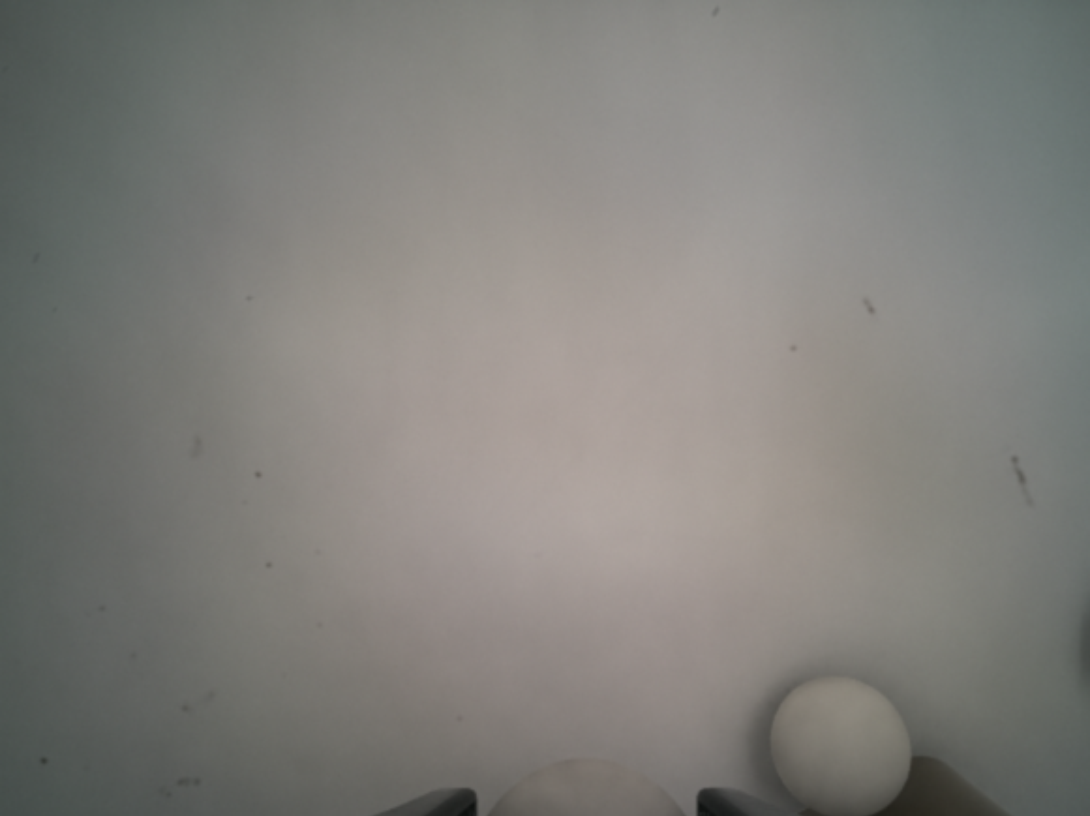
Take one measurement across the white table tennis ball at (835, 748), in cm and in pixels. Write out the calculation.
Actual size ≈ 3.9 cm
Edge pixels: (771, 748), (909, 748)
Apparent size = 909 - 771 = 138 px
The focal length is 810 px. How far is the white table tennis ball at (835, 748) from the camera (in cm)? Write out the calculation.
Depth = focal length * actual size / apparent size = 810 * 3.9 / 138 = 22.9 cm
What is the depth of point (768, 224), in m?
0.234
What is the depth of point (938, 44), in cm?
22.5
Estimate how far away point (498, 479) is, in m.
0.250
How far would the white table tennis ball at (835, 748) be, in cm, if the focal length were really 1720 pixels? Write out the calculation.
Depth = focal length * actual size / apparent size = 1720 * 3.9 / 138 = 48.6 cm
